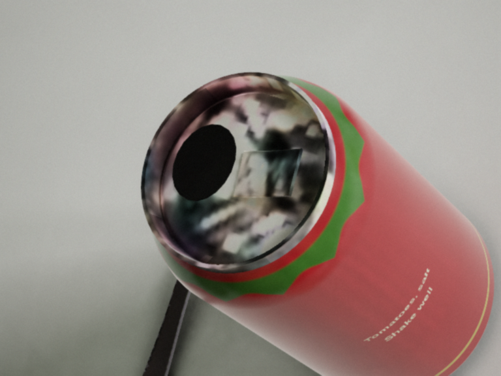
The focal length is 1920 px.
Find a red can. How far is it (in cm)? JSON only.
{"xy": [282, 172], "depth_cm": 49.3}
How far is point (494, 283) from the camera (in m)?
0.593
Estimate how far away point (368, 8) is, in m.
0.646
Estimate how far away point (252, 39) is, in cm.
66.3
